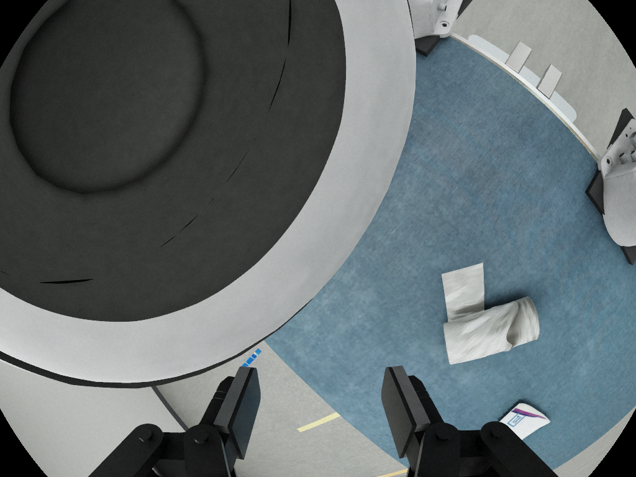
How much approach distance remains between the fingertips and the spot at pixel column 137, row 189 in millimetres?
12

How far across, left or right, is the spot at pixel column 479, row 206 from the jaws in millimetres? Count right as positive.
231

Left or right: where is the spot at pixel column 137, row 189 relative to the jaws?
left

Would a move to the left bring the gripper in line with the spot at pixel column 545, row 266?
no

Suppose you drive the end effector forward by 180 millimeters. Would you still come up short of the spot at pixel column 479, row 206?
yes

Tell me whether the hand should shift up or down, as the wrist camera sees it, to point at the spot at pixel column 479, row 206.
up

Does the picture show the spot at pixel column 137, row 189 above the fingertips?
yes

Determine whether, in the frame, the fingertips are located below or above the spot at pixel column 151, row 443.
above

